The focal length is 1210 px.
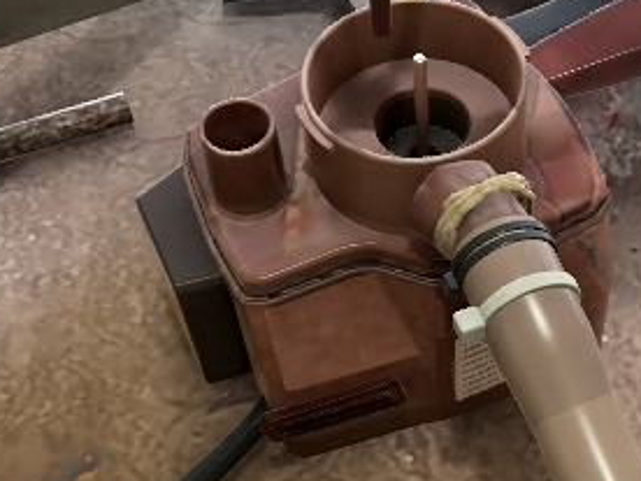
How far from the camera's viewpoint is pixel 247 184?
9.34 inches

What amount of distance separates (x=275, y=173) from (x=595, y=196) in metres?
0.064

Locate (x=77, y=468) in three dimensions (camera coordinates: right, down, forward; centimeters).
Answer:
(-5.4, 5.1, 27.4)

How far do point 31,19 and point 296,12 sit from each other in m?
0.084

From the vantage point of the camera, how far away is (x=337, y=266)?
0.241 metres

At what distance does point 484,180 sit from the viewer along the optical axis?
0.222 metres

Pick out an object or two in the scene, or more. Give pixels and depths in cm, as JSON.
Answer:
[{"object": "brown water pump", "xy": [279, 194], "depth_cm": 24.5}, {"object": "rusty metal rod", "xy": [101, 117], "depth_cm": 32.9}]

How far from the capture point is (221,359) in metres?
0.274

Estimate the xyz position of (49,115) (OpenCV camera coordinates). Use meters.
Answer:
(-0.070, -0.032, 0.329)

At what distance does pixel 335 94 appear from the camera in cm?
25.5

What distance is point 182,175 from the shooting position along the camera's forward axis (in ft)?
0.884

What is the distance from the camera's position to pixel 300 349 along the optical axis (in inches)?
9.61

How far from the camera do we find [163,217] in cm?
26.3
